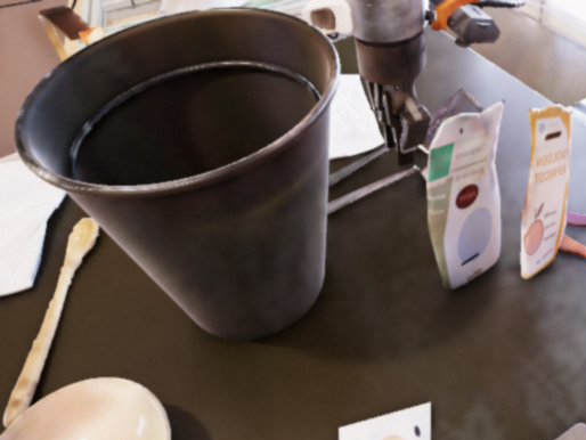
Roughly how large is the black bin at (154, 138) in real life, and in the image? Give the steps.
Physical size: about 29.4 cm
Opposite edges: (106, 36), (325, 239)
Size in the image = sqrt((325 - 106)^2 + (239 - 36)^2) = 299 px
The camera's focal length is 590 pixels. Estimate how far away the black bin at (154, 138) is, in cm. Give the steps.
Depth = focal length * physical size / size in the image = 590 * 29.4 / 299 = 58.0 cm
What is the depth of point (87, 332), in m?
0.672
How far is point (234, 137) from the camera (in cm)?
67.6
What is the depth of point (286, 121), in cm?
64.1
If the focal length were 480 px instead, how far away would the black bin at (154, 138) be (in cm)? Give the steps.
Depth = focal length * physical size / size in the image = 480 * 29.4 / 299 = 47.2 cm
